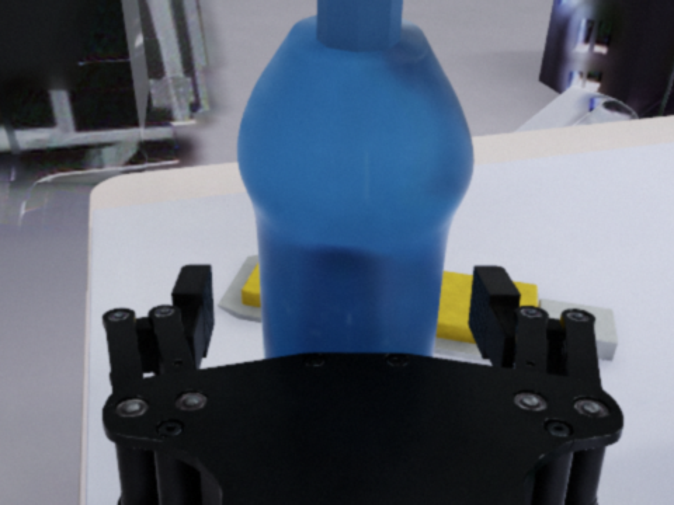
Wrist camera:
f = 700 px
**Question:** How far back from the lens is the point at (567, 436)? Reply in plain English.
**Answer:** The point at (567, 436) sits 0.117 m from the camera.

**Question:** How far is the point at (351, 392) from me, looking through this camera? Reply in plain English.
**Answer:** From where the picture was taken, the point at (351, 392) is about 0.127 m away.

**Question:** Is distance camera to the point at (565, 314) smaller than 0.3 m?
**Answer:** yep

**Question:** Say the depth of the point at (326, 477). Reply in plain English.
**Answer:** The estimated depth of the point at (326, 477) from the camera is 0.106 m.

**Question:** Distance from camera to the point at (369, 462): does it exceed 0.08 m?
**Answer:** yep

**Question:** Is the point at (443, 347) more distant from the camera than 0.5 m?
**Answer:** nope

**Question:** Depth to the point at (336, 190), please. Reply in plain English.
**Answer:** The distance from the camera to the point at (336, 190) is 0.137 m.

